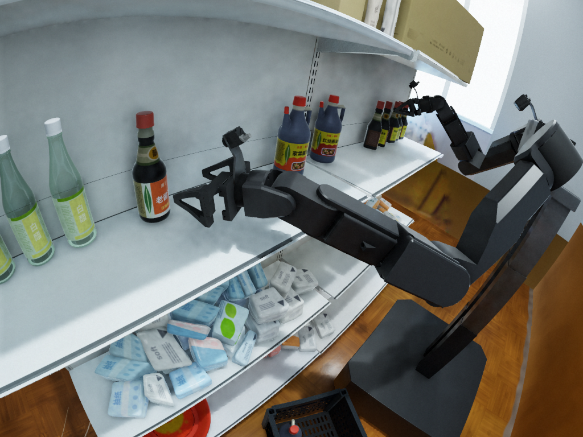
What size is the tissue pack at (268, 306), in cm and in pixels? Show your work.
Real span: about 10.1 cm
Opposite edges: (261, 290), (275, 320)
Apparent span = sqrt((275 - 261)^2 + (320 - 290)^2) = 33 px
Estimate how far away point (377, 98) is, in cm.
109.5
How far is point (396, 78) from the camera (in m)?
1.141
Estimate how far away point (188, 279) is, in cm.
42.2
